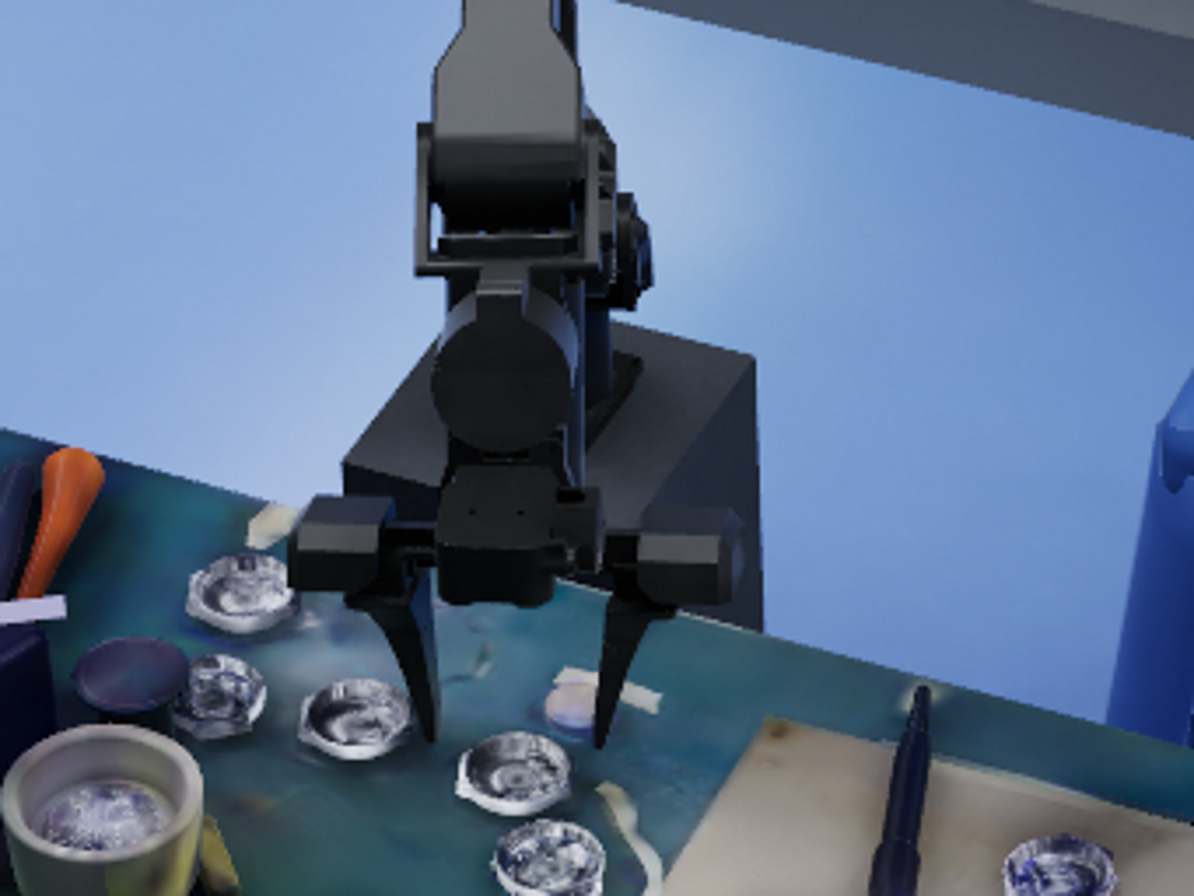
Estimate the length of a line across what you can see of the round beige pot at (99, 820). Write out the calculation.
Actual size: about 8.2 cm
Edges: (3, 827), (203, 827)
Apparent size = 203 - 3 = 200 px
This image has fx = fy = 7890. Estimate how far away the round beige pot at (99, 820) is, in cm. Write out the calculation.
Distance from the camera = focal length * actual size / apparent size = 7890 * 8.2 / 200 = 323.5 cm
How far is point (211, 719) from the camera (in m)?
3.393
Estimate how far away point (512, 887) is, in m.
3.284
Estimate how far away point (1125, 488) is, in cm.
444.5
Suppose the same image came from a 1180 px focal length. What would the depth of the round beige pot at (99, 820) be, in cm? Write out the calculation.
Distance from the camera = focal length * actual size / apparent size = 1180 * 8.2 / 200 = 48.4 cm
